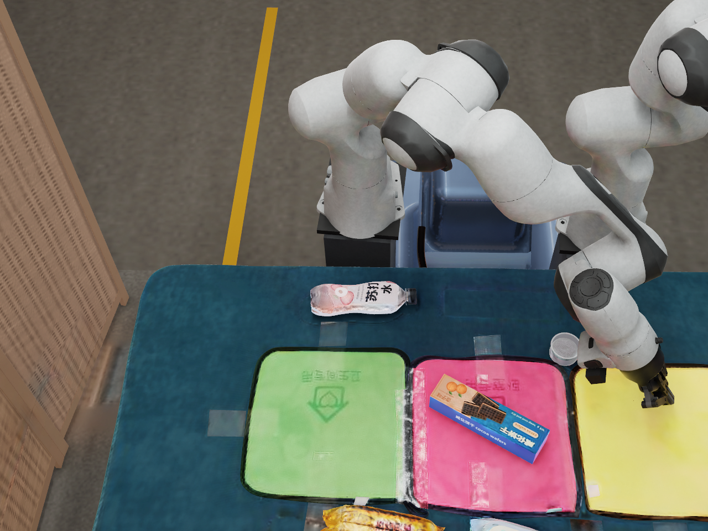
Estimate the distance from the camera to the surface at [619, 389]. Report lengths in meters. roughly 1.64m
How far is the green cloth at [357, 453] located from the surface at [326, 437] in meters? roughly 0.06m
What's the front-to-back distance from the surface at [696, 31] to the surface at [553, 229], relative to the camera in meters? roughly 1.09m
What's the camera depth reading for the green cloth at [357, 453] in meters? roughly 1.59m
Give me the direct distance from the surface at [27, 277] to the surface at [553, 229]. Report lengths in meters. roughly 1.29m
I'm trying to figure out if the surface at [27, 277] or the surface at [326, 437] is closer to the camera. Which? the surface at [326, 437]
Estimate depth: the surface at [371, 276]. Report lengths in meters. roughly 1.81m
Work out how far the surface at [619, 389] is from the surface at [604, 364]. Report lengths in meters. roughly 0.20m
